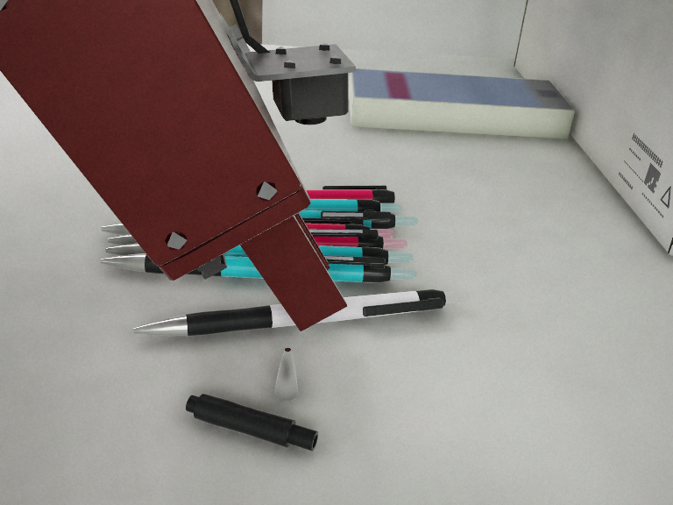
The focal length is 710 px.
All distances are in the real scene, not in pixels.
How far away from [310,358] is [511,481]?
0.300 ft

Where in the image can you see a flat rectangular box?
[401, 104]

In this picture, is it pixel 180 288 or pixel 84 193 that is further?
pixel 84 193

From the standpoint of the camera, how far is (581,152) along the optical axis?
0.492 metres

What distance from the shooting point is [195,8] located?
0.153 m

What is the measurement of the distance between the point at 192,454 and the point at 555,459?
0.416ft

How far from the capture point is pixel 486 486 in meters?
0.238

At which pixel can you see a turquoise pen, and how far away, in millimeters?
(348, 267), 329 millimeters

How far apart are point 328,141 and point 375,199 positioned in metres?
0.099

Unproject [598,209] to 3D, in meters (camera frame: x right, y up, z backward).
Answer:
(0.156, 0.026, -0.419)

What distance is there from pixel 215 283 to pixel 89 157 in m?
0.168

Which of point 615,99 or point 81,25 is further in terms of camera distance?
point 615,99

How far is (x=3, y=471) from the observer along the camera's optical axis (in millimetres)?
230

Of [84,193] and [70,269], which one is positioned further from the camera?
[84,193]

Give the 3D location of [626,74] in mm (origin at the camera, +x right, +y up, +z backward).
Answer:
(176, 108, -429)

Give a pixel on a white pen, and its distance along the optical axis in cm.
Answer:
(395, 301), 31.0 cm

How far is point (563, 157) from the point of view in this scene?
0.482 meters

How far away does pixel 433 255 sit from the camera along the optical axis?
36.2cm

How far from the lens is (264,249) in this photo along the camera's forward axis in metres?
0.262

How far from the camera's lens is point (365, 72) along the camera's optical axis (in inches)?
21.29
